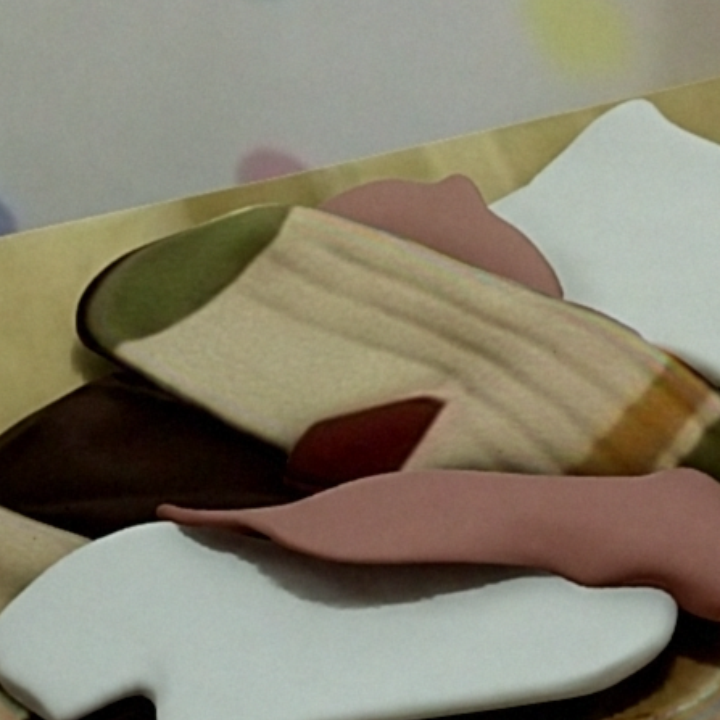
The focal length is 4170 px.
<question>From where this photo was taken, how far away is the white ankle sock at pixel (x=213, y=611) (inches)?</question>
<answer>Approximately 36.7 inches.</answer>
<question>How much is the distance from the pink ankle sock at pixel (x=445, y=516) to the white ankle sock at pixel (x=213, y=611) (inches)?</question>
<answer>Approximately 2.2 inches.</answer>
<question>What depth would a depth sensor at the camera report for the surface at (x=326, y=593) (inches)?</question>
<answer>Approximately 36.6 inches.</answer>
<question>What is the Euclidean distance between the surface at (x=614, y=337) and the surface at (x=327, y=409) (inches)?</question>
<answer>Approximately 3.0 inches.</answer>
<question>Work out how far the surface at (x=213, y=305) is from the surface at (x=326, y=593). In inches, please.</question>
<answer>Approximately 5.7 inches.</answer>
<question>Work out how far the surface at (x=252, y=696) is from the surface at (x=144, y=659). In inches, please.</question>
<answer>Approximately 1.3 inches.</answer>
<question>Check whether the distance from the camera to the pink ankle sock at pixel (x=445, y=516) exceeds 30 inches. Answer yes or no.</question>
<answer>Yes.</answer>
